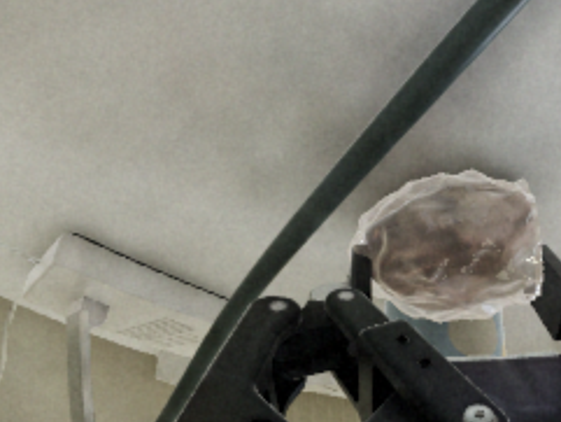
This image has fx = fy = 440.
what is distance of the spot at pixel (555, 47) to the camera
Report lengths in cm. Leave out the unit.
9.0
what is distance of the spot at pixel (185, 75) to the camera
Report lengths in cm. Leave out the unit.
12.0
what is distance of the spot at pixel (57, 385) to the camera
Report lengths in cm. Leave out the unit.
40.1
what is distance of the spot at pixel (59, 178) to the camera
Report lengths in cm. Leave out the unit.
17.5
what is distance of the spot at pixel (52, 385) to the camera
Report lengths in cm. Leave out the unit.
39.8
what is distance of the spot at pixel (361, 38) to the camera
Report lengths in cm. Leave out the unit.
10.2
